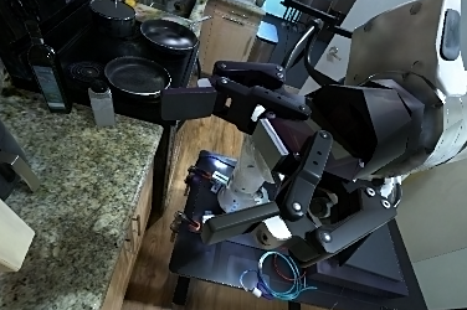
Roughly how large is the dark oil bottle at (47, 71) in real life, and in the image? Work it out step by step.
Real size ≈ 27.9 cm
Edge pixels: (34, 31), (61, 113)
Size in pixels = √((61 - 34)² + (113 - 31)²) = 86 px
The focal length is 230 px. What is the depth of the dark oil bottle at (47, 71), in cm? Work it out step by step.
Depth = focal length × real size / size in pixels = 230 × 27.9 / 86 = 74.6 cm
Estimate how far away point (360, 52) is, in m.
0.190
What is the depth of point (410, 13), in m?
0.157
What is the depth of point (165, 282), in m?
1.486
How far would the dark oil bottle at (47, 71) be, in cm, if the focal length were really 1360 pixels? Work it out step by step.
Depth = focal length × real size / size in pixels = 1360 × 27.9 / 86 = 441.2 cm
